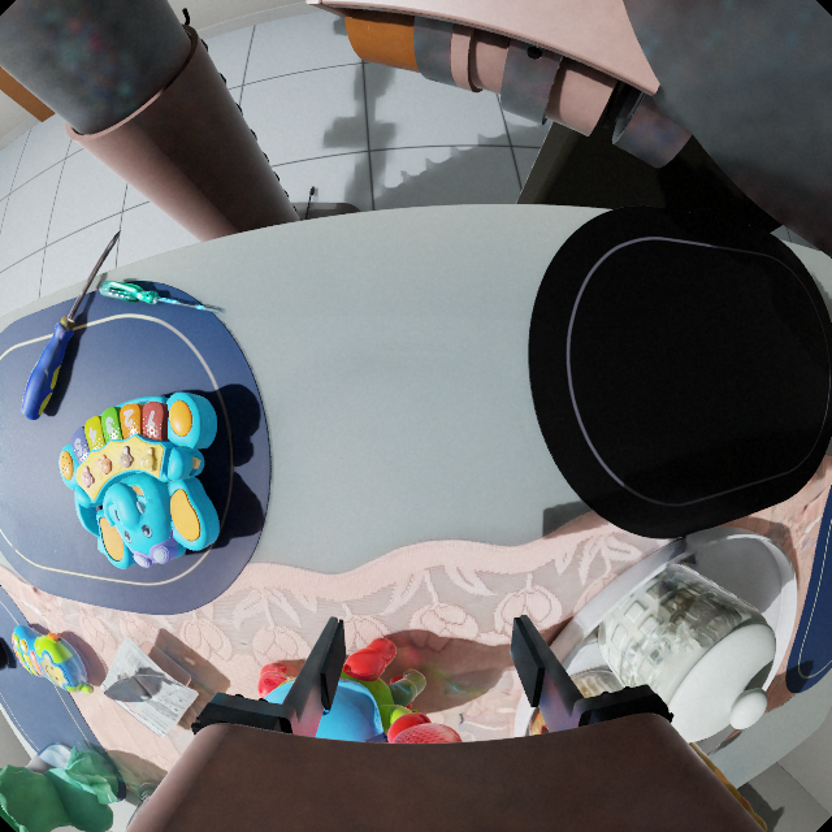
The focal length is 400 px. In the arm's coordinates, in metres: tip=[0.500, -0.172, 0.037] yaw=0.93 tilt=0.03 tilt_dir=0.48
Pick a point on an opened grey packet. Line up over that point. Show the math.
Opened grey packet: at (138, 683)
Where the gripper would land: (419, 551)
Gap right in the picture ≈ -0.263 m
Gap up in the picture ≈ -0.145 m
Picture right, in the arm's axes = (cos(yaw), sin(yaw)) = (cos(0.93), sin(0.93)) = (0.598, 0.802)
Picture up, in the arm's axes = (-sin(yaw), cos(yaw)) = (-0.802, 0.598)
Move = gap right × picture right + gap up × picture up = -0.263 × (0.598, 0.802) + (-0.145) × (-0.802, 0.598) = (-0.041, -0.298) m
Target = tip + move = (0.500, -0.172) + (-0.041, -0.298) = (0.459, -0.470) m
Length of the move = √((-0.041)² + (-0.298)²) = 0.301 m
Already lined up (within 0.02 m)? 0.301 ≥ 0.02, so no
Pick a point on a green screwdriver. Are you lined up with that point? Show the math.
Green screwdriver: at (113, 287)
Where the gripper would land: (419, 551)
Gap right in the picture ≈ -0.257 m
Gap up in the picture ≈ 0.211 m
Picture right, in the arm's axes = (cos(yaw), sin(yaw)) = (cos(0.93), sin(0.93)) = (0.598, 0.802)
Picture up, in the arm's axes = (-sin(yaw), cos(yaw)) = (-0.802, 0.598)
Move = gap right × picture right + gap up × picture up = -0.257 × (0.598, 0.802) + 0.211 × (-0.802, 0.598) = (-0.323, -0.080) m
Target = tip + move = (0.500, -0.172) + (-0.323, -0.080) = (0.177, -0.252) m
Length of the move = √((-0.323)² + (-0.080)²) = 0.333 m
Lined up (within 0.02 m)? 0.333 ≥ 0.02, so no
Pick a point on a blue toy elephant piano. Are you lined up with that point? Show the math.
Blue toy elephant piano: at (160, 493)
Where the gripper would land: (419, 551)
Gap right in the picture ≈ -0.187 m
Gap up in the picture ≈ 0.048 m
Picture right, in the arm's axes = (cos(yaw), sin(yaw)) = (cos(0.93), sin(0.93)) = (0.598, 0.802)
Picture up, in the arm's axes = (-sin(yaw), cos(yaw)) = (-0.802, 0.598)
Move = gap right × picture right + gap up × picture up = -0.187 × (0.598, 0.802) + 0.048 × (-0.802, 0.598) = (-0.150, -0.121) m
Target = tip + move = (0.500, -0.172) + (-0.150, -0.121) = (0.350, -0.293) m
Length of the move = √((-0.150)² + (-0.121)²) = 0.193 m
Lined up (within 0.02 m)? 0.193 ≥ 0.02, so no
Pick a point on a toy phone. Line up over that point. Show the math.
Toy phone: at (44, 649)
Where the gripper would land: (419, 551)
Gap right in the picture ≈ -0.409 m
Gap up in the picture ≈ -0.149 m
Picture right, in the arm's axes = (cos(yaw), sin(yaw)) = (cos(0.93), sin(0.93)) = (0.598, 0.802)
Picture up, in the arm's axes = (-sin(yaw), cos(yaw)) = (-0.802, 0.598)
Move = gap right × picture right + gap up × picture up = -0.409 × (0.598, 0.802) + (-0.149) × (-0.802, 0.598) = (-0.125, -0.417) m
Target = tip + move = (0.500, -0.172) + (-0.125, -0.417) = (0.375, -0.589) m
Length of the move = √((-0.125)² + (-0.417)²) = 0.435 m
Already lined up (within 0.02 m)? 0.435 ≥ 0.02, so no
